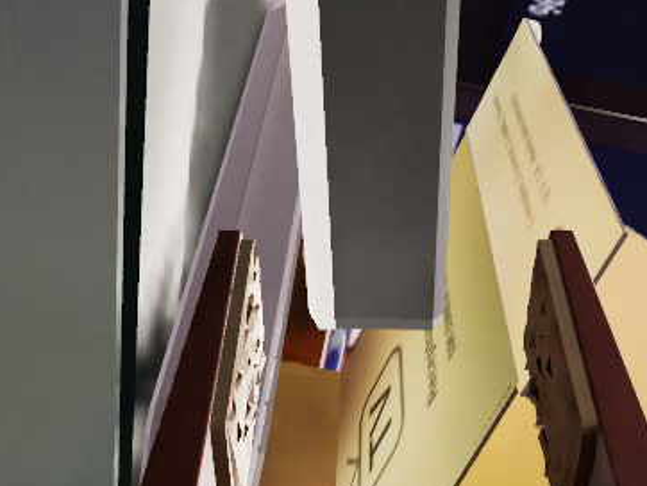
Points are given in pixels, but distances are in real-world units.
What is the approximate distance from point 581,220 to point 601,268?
0.097 ft

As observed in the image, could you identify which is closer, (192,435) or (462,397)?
(192,435)

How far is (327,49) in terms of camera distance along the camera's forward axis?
0.15 m

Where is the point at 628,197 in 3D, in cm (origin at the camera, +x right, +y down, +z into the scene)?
(24.7, -3.7, 80.3)

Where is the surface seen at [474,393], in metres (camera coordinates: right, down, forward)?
(0.053, 0.053, 0.354)

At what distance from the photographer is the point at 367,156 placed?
0.16m

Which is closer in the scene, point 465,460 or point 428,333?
point 465,460

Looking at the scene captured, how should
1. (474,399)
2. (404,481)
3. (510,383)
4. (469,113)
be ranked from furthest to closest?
(469,113) > (404,481) > (474,399) > (510,383)

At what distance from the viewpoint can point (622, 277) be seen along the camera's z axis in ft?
0.95

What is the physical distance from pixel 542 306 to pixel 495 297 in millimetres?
227

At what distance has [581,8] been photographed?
2.077 feet

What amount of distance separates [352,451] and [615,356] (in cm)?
36.9

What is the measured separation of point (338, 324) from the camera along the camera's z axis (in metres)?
0.19

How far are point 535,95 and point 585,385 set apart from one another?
298 mm

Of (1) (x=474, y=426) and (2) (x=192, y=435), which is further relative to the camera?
(1) (x=474, y=426)

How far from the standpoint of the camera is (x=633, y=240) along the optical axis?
0.937 feet

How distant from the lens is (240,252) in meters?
0.15

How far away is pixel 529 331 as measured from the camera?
15.4 centimetres

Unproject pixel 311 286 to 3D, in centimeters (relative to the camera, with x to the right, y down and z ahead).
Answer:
(-0.2, 0.8, 18.4)

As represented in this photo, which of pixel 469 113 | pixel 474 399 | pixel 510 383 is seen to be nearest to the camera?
pixel 510 383

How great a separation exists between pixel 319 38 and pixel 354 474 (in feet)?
1.15

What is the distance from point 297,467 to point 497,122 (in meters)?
0.20

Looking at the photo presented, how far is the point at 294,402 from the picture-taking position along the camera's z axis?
1.789 ft
